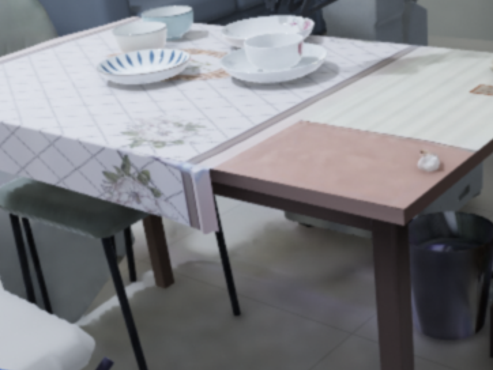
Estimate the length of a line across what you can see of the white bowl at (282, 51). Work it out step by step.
Actual size ≈ 10.8 cm
Opposite edges: (245, 52), (302, 52)
Size in the image = 302 - 245 = 57 px
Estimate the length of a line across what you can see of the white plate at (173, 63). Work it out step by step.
Actual size ≈ 17.1 cm
Opposite edges: (99, 72), (189, 61)
Size in the image = √((189 - 99)² + (72 - 61)²) = 91 px
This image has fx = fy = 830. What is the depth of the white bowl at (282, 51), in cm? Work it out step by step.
Distance = focal length × actual size / size in the image = 830 × 10.8 / 57 = 157.3 cm
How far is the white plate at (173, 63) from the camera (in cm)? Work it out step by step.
Distance = focal length × actual size / size in the image = 830 × 17.1 / 91 = 156.0 cm
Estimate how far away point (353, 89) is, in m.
1.51
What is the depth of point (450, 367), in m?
1.98
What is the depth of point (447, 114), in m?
1.35
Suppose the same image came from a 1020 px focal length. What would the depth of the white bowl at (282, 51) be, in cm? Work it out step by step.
Distance = focal length × actual size / size in the image = 1020 × 10.8 / 57 = 193.3 cm
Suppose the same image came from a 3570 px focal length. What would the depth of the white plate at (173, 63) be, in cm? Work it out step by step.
Distance = focal length × actual size / size in the image = 3570 × 17.1 / 91 = 670.8 cm
